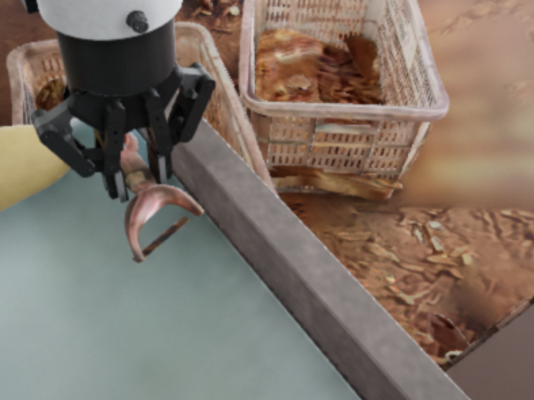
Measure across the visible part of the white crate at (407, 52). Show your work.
Physical size ≈ 36.5 cm
Opposite edges: (239, 65), (438, 75)
Apparent size = sqrt((438 - 239)^2 + (75 - 65)^2) = 199 px
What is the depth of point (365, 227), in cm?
118.3
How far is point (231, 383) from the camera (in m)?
0.462
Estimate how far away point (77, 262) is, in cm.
52.6
